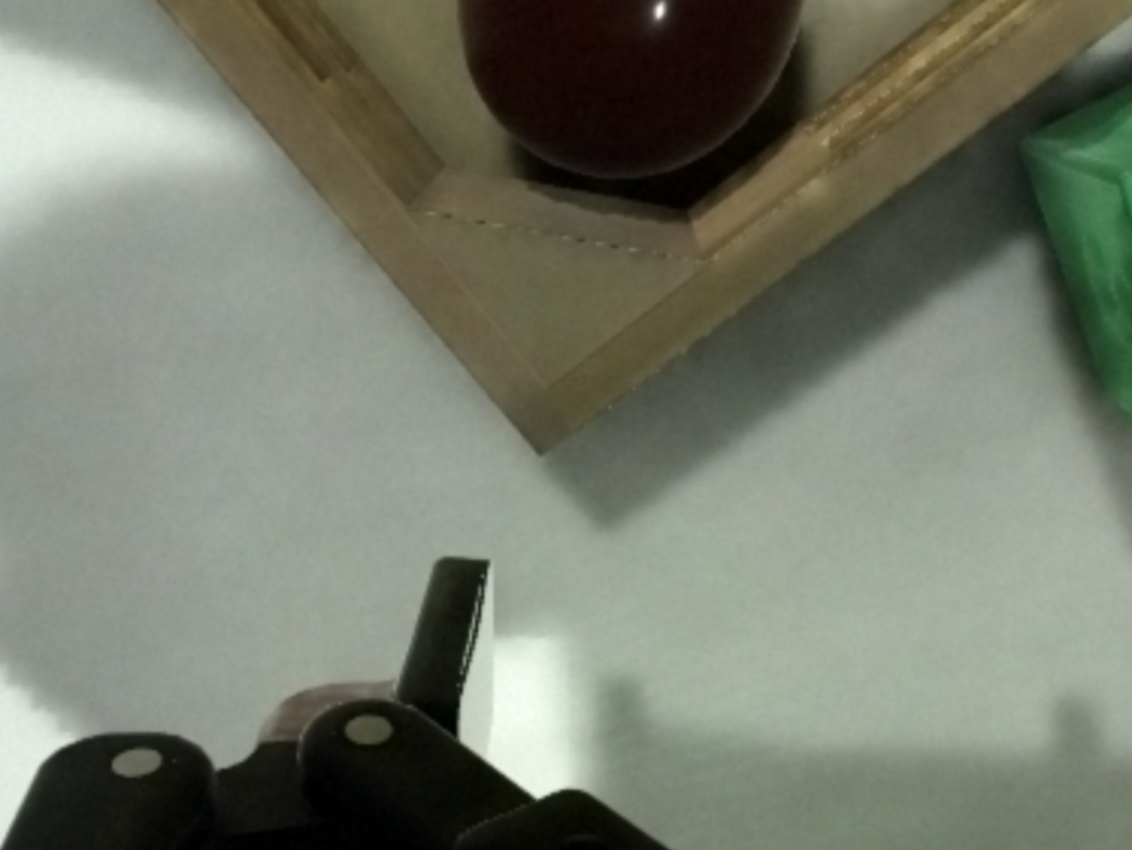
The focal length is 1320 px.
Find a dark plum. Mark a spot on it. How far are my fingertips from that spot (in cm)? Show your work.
Where the fingertips would meet: pixel (829, 592), depth ~ 17.2 cm
Dark plum: pixel (603, 31), depth ~ 18.6 cm
Forward = object depth - fingertip depth = 18.6 - 17.2 = 1.4 cm
Right of the fingertips ~ -2.9 cm
Down from the fingertips ~ -7.9 cm
Distance = sqrt(forward**2 + right**2 + down**2) = sqrt(1.4**2 + (-2.9)**2 + (-7.9)**2) = 8.5 cm
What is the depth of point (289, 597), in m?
0.28
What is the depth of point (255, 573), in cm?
27.6
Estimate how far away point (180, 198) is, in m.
0.24
